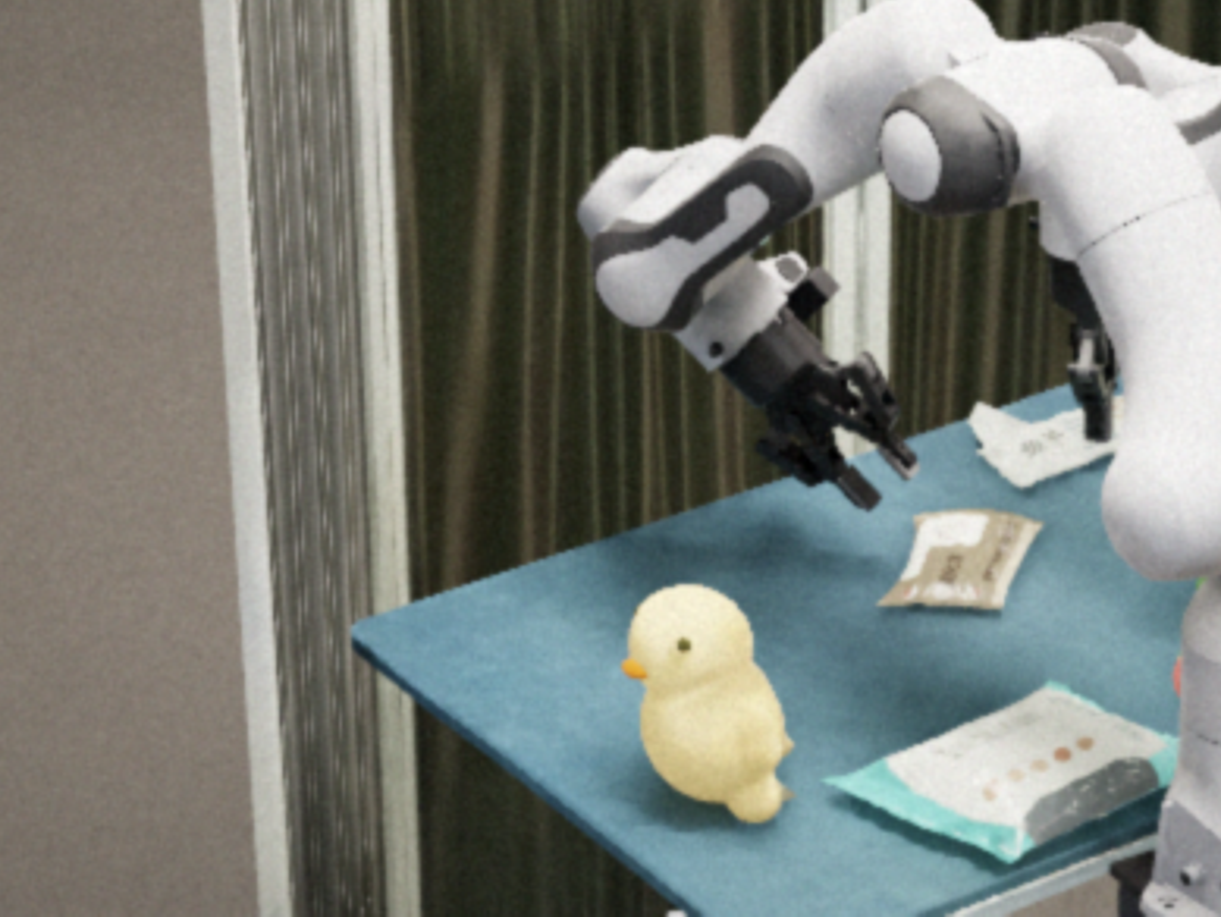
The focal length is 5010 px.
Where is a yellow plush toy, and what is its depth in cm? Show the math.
Location: (720, 733)
Edge pixels: (662, 591), (745, 819)
Apparent span = sqrt((745 - 662)**2 + (819 - 591)**2) = 243 px
Physical span ~ 18.2 cm
Depth = focal length * physical span / apparent span = 5010 * 18.2 / 243 = 375.2 cm
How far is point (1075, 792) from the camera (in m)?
3.728
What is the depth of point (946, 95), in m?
3.585
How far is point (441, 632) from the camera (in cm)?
403.0
